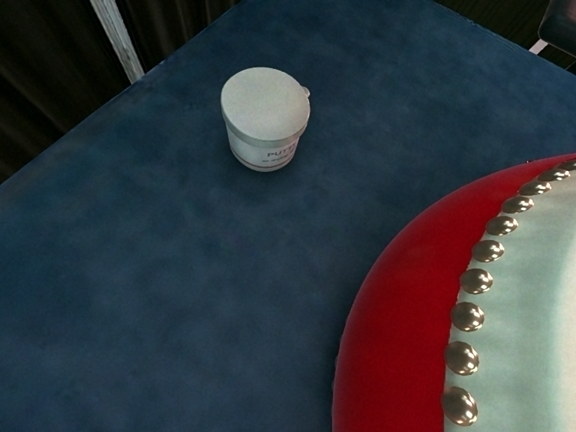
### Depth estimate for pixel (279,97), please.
roughly 179 mm

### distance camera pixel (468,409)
roughly 67 mm

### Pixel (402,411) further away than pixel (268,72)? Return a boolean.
false

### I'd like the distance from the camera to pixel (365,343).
roughly 102 mm

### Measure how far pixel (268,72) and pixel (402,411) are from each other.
roughly 188 mm

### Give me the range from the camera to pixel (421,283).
roughly 94 mm

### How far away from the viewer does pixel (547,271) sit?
roughly 72 mm

